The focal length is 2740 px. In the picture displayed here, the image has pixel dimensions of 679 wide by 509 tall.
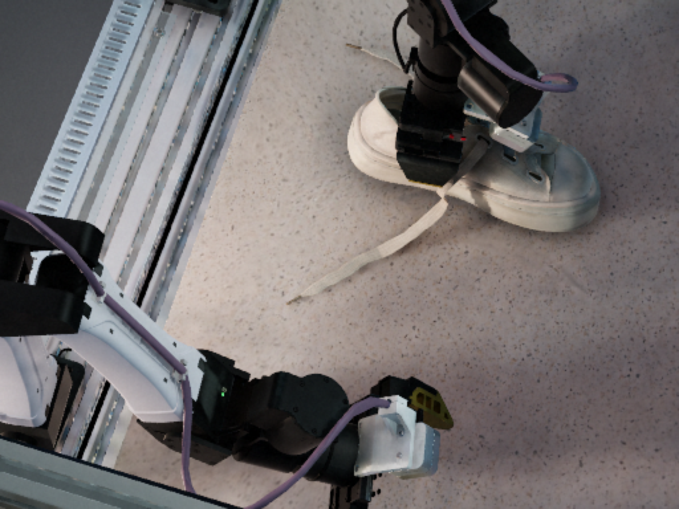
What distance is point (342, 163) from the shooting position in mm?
2718

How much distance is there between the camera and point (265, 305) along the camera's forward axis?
104.10 inches

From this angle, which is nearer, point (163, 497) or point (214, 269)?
point (163, 497)

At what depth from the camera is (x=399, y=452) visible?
234.5 centimetres

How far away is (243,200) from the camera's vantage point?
8.840 feet

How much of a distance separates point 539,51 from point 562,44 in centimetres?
2.6

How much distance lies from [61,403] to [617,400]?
0.544 meters

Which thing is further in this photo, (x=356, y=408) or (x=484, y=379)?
(x=484, y=379)

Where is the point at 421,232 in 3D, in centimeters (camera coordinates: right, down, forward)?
(7.9, -2.1, 266.3)

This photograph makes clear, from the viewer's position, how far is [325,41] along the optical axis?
2780 millimetres

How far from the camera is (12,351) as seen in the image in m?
2.279

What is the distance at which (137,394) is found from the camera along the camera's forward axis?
2.294m

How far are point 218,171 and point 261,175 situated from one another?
52mm

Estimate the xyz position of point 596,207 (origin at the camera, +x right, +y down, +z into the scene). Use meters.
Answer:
(0.251, -0.046, 2.679)

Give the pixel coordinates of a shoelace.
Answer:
[391,247]

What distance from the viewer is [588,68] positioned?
9.118 ft

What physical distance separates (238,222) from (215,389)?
37.3cm

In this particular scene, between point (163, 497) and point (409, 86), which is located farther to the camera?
point (409, 86)
